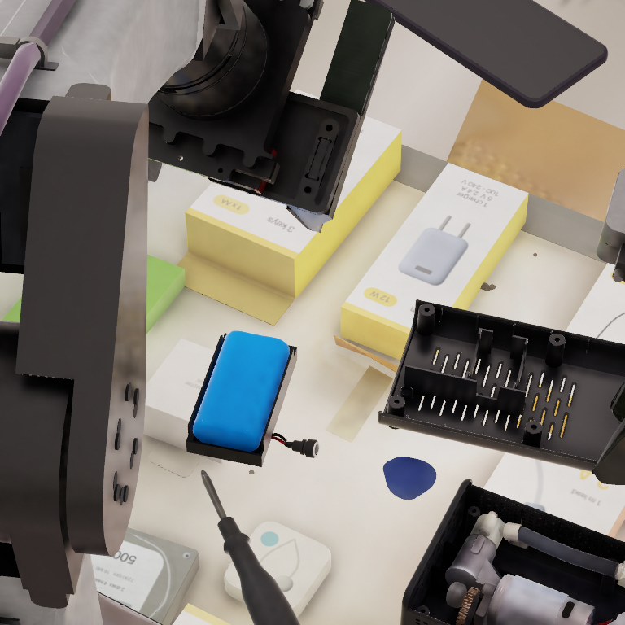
Estimate depth: the blue battery pack located at (251, 386). I need it in centimetres. Answer in a sentence. The camera is separated from the blue battery pack located at (251, 386) by 104.0 cm.
Depth estimate for the black plastic case located at (528, 358), please. I need it in centimetres. Answer in a sentence. The black plastic case located at (528, 358) appears at a camera distance of 108.2 cm.
The point at (565, 75) — depth? I need it in centimetres. Answer in a sentence. From the viewpoint of this photo, the point at (565, 75) is 122.6 cm away.
What distance is the black screwdriver located at (261, 609) from the camera at? I need it in centimetres. Answer in a sentence. From the viewpoint of this photo, the black screwdriver located at (261, 609) is 95.2 cm away.
Find the depth of the point at (290, 102). I need it in centimetres. Answer in a sentence. The depth of the point at (290, 102) is 89.6 cm.
What's the depth to the blue pry pick located at (401, 475)? I need it in centimetres. Answer in a sentence. The picture puts the blue pry pick located at (401, 475) at a depth of 102.9 cm.
